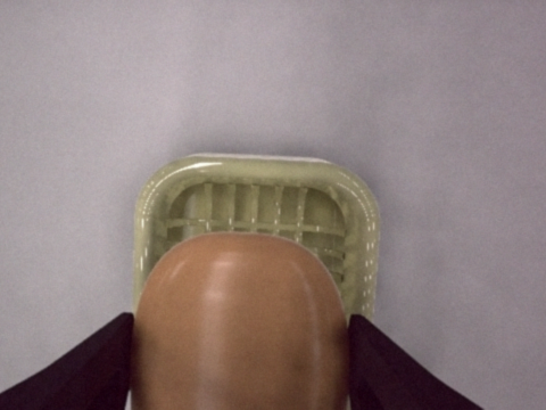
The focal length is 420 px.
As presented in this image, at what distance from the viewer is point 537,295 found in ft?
0.607

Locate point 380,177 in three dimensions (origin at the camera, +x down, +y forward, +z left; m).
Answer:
(-0.011, 0.175, -0.044)

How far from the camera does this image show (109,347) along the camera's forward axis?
9.1 centimetres

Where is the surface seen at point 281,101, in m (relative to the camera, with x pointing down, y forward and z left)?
(-0.042, 0.169, -0.003)

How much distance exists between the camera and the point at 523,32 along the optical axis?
0.558 ft

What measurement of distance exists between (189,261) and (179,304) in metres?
0.011

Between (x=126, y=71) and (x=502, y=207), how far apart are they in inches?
6.43

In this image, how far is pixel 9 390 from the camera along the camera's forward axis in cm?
6.8

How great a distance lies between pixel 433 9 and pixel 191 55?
9.6 cm

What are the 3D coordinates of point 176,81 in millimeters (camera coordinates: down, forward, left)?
(-50, 166, 39)

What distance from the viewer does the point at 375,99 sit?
171 millimetres

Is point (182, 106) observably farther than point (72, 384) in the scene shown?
Yes

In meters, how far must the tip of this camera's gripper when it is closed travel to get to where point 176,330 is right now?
0.020

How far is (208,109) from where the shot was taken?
0.169 m

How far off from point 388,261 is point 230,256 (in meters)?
0.099

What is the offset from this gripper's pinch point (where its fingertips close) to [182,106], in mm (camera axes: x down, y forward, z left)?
(-75, 55, 28)

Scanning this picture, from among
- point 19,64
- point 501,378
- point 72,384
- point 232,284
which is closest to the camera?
point 72,384

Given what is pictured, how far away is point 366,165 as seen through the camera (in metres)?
0.174

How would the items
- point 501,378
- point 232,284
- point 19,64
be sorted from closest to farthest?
point 232,284
point 19,64
point 501,378

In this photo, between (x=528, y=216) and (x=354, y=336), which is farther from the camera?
(x=528, y=216)

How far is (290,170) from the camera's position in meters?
0.139

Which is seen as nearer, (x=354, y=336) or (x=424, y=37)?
(x=354, y=336)

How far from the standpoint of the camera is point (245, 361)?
10.0cm

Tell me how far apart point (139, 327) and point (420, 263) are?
0.405ft

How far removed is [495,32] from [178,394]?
17.2 cm

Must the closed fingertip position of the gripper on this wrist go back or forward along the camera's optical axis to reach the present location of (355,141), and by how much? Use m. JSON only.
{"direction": "forward", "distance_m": 0.060}

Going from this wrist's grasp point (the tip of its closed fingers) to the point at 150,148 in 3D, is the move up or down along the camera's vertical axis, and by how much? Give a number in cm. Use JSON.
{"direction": "up", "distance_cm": 5.8}
